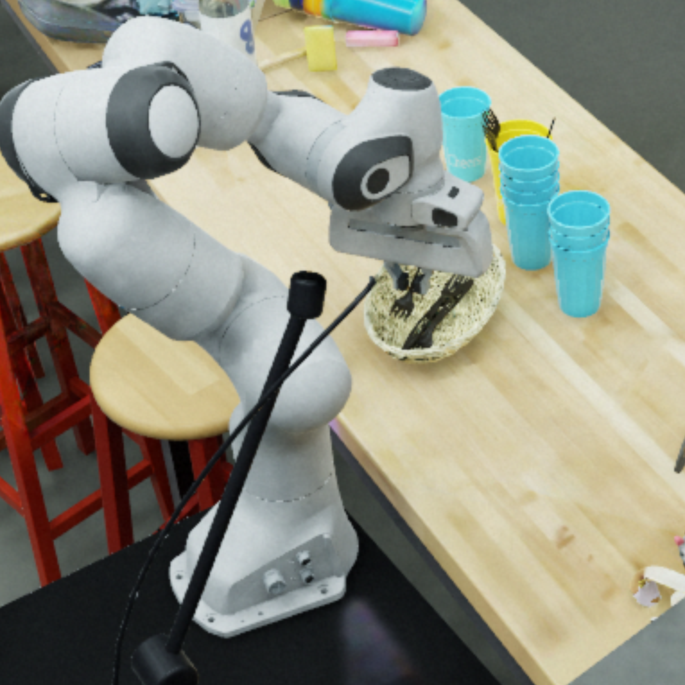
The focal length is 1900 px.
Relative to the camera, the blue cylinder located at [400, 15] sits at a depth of 2.86 m.
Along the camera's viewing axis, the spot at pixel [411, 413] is 2.27 m out.
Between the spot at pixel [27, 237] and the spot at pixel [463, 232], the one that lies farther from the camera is the spot at pixel [27, 237].
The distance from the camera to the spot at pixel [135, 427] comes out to 2.60 m.
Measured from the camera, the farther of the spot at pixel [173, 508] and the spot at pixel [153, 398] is the spot at pixel [173, 508].
